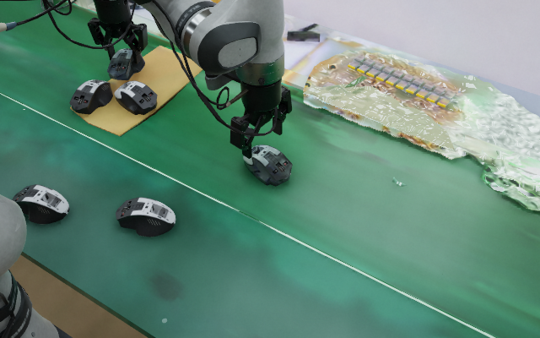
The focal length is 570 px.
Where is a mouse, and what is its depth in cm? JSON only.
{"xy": [125, 67], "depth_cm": 136.7}
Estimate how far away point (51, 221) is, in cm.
111.4
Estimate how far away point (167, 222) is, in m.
1.084
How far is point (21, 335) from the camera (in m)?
0.801
